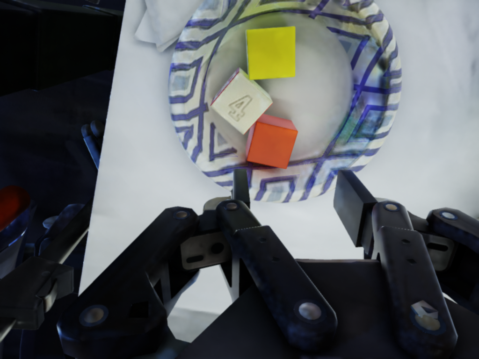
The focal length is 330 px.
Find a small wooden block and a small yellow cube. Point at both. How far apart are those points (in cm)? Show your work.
Small wooden block: pixel (243, 96), depth ≈ 21.5 cm
Small yellow cube: pixel (278, 62), depth ≈ 20.7 cm
Difference across the image ≈ 2.9 cm
Depth difference = 21.5 − 20.7 = 0.8 cm
Straight-line distance = √(difference across the image² + depth difference²) = √(2.9² + 0.8²) = 3.0 cm
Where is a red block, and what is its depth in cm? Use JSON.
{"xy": [270, 136], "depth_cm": 22.6}
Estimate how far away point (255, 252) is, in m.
0.09
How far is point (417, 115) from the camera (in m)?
0.25
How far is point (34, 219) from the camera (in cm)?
115.8
